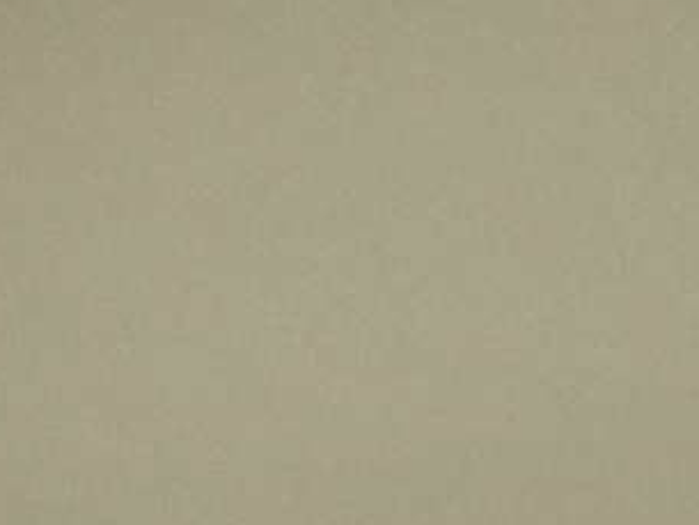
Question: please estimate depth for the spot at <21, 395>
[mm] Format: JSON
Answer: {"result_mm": 466}

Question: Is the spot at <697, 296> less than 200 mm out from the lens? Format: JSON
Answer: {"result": false}

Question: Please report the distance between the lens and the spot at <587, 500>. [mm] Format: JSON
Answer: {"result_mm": 498}

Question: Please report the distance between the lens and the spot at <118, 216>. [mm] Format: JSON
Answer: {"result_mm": 448}

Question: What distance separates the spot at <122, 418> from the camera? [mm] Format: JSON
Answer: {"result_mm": 472}

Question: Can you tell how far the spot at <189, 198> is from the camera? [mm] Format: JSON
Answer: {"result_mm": 448}

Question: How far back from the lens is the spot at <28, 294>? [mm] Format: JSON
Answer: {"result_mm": 454}

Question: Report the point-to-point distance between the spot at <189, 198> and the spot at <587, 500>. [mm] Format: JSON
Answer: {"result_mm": 88}

